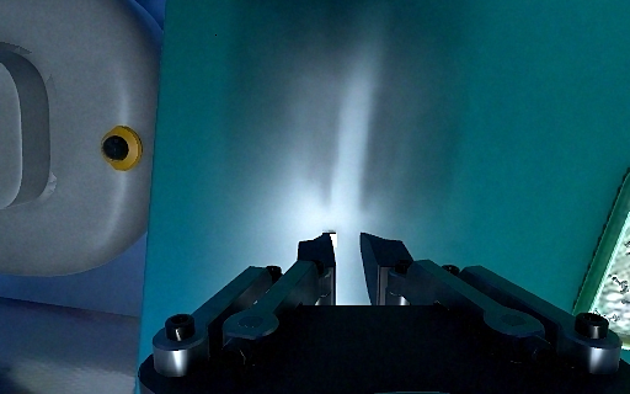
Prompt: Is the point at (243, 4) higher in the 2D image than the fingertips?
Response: Yes.

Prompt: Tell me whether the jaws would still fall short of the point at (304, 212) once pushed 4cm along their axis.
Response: No.

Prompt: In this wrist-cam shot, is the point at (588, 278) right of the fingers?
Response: Yes.

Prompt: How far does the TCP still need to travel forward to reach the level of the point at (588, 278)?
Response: Estimated 1.4cm.

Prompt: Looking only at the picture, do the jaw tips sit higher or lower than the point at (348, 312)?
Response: The jaw tips are higher in the picture.

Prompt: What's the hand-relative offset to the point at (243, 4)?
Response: Travel 4.5cm to the left, 10.3cm up and 1.6cm forward.

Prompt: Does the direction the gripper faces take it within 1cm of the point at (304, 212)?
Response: No.

